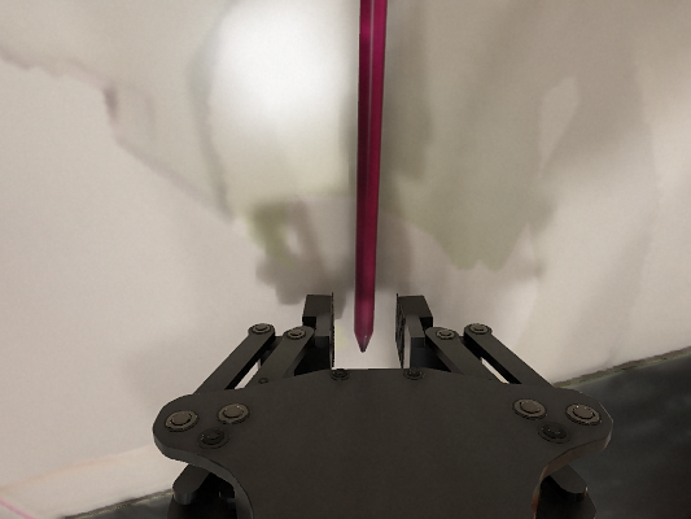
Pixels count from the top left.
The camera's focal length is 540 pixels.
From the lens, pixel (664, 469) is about 0.220 meters away.
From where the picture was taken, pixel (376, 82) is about 0.140 meters away.
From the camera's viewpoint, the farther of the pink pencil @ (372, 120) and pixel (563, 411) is the pink pencil @ (372, 120).
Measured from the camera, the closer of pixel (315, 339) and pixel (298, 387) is pixel (298, 387).
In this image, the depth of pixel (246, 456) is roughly 0.096 meters.
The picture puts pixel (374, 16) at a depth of 0.132 meters.
